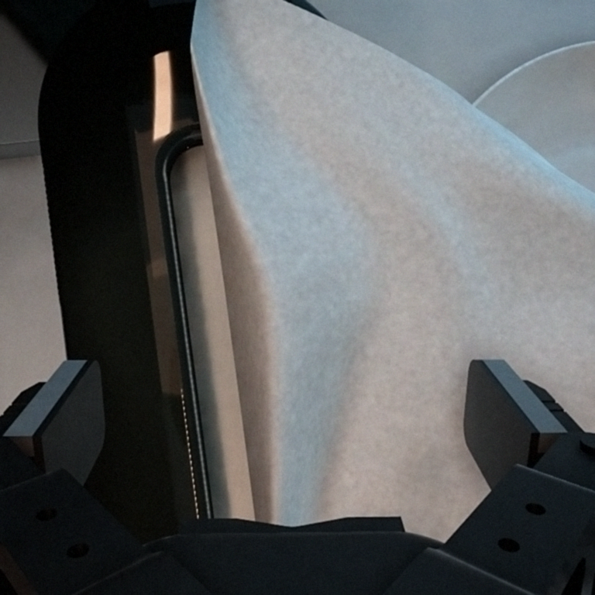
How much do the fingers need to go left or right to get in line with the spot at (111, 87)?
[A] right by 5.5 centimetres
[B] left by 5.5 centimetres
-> B
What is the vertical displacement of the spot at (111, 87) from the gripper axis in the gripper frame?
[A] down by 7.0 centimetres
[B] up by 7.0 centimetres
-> B
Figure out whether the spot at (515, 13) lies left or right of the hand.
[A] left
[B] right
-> B
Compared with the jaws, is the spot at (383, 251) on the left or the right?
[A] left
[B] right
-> B
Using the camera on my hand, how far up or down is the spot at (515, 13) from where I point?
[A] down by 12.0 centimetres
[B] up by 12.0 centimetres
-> B
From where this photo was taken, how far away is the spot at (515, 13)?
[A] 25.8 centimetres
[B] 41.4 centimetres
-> B
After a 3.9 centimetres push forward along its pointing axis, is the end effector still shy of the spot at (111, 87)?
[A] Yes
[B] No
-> A
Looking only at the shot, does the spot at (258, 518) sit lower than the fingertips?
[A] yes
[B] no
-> A
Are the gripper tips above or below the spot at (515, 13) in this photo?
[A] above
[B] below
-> B
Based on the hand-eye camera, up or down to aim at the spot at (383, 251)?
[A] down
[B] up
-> B
